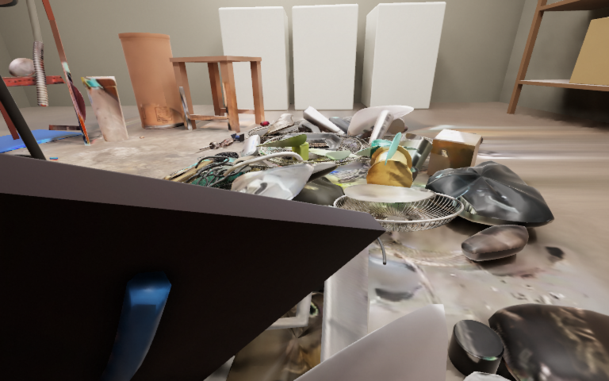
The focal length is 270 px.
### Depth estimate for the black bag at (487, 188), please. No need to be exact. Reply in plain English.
68 cm or so.

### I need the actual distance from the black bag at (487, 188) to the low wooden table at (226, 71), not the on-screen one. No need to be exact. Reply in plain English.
149 cm

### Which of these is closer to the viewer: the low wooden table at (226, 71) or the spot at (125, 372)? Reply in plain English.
The spot at (125, 372), by the look of it.

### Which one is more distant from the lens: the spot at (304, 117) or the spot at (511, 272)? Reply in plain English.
Farther: the spot at (304, 117)

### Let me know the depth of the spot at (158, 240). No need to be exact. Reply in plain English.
Close to 6 cm.

